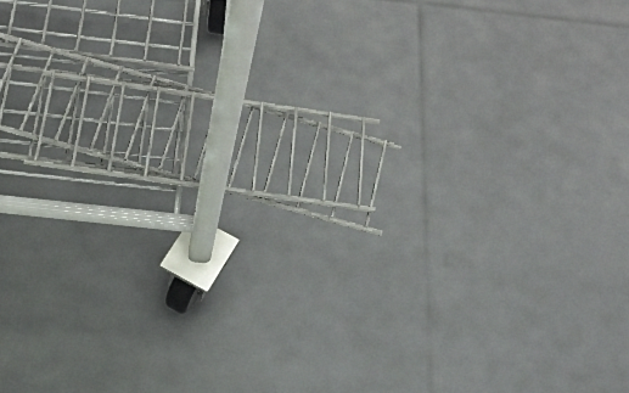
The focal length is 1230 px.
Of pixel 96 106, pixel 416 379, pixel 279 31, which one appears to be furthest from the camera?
pixel 279 31

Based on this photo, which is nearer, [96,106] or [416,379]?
[416,379]

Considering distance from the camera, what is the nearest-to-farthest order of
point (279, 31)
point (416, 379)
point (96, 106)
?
point (416, 379) → point (96, 106) → point (279, 31)

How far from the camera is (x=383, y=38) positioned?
1.069m

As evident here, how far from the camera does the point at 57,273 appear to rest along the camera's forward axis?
0.918m

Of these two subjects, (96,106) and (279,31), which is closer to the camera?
(96,106)

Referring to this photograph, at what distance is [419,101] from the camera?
104.4 cm

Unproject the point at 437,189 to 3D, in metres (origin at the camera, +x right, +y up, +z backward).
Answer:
(0.101, 0.006, -1.006)

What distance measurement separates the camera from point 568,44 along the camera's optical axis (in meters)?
1.099

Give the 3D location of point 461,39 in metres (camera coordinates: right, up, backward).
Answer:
(0.129, 0.138, -1.082)

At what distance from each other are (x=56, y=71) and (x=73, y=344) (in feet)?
0.650

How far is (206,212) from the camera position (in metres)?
0.810

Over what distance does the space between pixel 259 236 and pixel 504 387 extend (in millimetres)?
220

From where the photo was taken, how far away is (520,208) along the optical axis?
1010 millimetres

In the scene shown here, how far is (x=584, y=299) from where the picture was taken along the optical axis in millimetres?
980

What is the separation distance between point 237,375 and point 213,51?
11.25 inches

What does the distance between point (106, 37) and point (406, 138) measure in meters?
0.264

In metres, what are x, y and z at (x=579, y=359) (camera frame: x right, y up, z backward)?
(0.206, -0.127, -0.955)

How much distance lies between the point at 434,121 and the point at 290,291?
0.673ft

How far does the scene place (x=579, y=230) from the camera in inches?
39.75

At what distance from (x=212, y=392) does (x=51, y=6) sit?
307 millimetres

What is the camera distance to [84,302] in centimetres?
91.0
